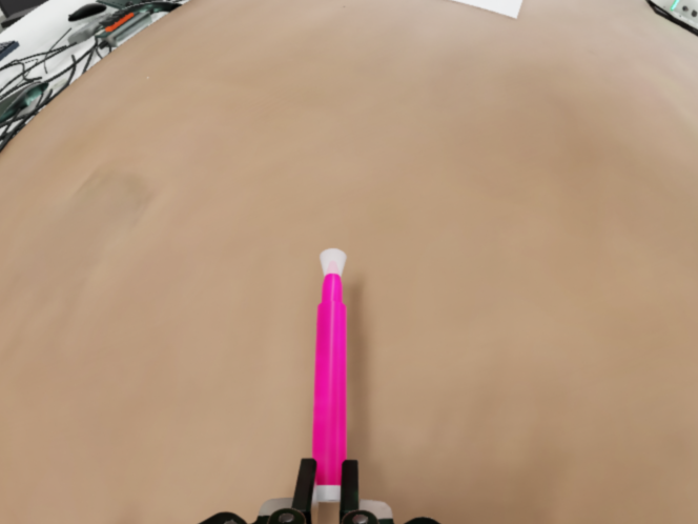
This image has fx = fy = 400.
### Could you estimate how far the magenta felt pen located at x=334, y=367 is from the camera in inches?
6.9 inches

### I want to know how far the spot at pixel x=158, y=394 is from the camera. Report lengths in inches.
8.7 inches

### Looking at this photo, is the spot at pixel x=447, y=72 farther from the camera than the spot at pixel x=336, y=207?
Yes

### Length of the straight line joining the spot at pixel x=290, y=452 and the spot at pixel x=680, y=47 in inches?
41.9 inches

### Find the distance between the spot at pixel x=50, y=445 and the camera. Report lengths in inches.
7.7 inches

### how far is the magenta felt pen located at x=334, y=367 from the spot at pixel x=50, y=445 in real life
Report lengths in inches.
8.2 inches

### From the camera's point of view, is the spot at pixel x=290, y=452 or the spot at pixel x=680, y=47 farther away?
The spot at pixel x=680, y=47

